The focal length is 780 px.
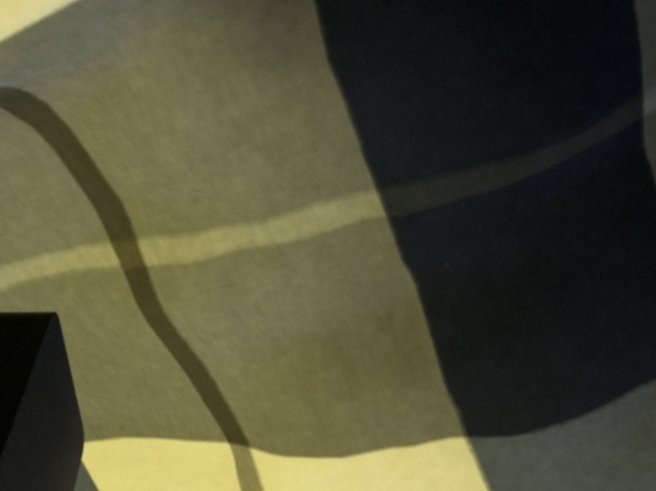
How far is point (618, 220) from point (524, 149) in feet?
0.120

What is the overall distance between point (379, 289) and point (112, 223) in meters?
0.073

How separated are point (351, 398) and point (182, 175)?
79 mm

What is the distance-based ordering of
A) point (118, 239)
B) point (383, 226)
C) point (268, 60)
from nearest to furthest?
point (268, 60) < point (383, 226) < point (118, 239)

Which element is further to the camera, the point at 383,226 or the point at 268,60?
the point at 383,226

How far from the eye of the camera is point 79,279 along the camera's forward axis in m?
0.223

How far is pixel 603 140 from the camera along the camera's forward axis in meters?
0.178

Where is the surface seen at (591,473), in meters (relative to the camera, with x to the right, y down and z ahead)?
(0.072, 0.062, 0.220)

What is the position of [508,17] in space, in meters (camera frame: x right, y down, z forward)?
(0.035, -0.044, 0.150)

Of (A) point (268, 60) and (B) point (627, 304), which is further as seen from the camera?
(B) point (627, 304)

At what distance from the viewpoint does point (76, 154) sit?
192 mm

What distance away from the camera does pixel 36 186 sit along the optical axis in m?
0.200

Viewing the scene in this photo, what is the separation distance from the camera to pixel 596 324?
0.198m

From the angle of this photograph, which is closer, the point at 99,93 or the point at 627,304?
the point at 99,93

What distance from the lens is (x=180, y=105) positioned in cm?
16.7

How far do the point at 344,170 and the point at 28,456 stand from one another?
0.117 m

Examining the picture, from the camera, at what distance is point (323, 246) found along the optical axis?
0.192m

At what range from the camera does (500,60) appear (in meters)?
0.156

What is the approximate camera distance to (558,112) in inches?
6.49

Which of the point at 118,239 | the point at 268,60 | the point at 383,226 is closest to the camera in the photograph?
the point at 268,60

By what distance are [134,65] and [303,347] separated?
3.60 inches

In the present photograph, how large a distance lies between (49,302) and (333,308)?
0.295 ft

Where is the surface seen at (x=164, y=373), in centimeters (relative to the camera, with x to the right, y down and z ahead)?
(-5.1, 4.0, 24.0)
